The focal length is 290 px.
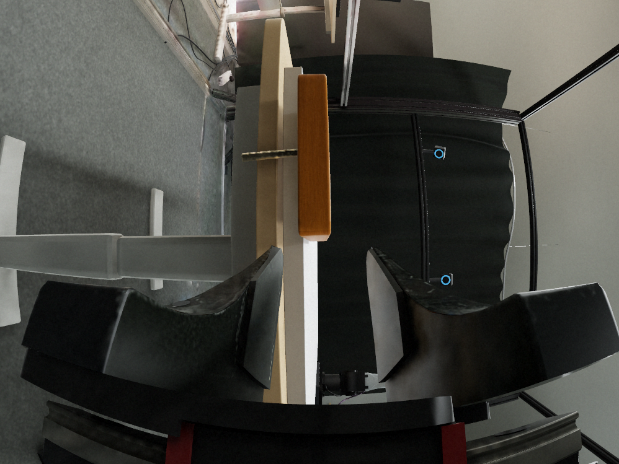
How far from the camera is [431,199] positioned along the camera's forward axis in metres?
1.867

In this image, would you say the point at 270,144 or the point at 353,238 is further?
the point at 353,238

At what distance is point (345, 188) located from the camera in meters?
1.903

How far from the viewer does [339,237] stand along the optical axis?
1948 mm

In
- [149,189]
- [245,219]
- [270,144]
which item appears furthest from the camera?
[149,189]

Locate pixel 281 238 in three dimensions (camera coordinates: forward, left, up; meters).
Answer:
(0.249, 0.024, -0.006)

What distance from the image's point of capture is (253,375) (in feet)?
0.283

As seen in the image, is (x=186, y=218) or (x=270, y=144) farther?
(x=186, y=218)

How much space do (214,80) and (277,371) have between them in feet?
5.658

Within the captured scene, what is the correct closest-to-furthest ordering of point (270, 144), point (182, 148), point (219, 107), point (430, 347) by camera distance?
point (430, 347) < point (270, 144) < point (182, 148) < point (219, 107)

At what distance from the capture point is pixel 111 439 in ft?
0.087

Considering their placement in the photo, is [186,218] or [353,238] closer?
[186,218]

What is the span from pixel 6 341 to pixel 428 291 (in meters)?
0.699

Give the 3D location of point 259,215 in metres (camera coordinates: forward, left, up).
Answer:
(0.229, 0.039, 0.013)

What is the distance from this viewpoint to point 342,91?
4.848ft

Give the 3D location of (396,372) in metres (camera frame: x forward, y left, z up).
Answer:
(0.094, -0.031, -0.050)

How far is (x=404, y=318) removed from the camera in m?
0.081

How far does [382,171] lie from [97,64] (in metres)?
1.676

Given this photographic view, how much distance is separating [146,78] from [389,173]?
1515 mm

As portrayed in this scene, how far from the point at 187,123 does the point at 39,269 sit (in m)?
1.070

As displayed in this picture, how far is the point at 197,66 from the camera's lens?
1230 millimetres

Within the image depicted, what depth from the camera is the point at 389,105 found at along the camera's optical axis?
1.630m

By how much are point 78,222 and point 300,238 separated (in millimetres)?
662
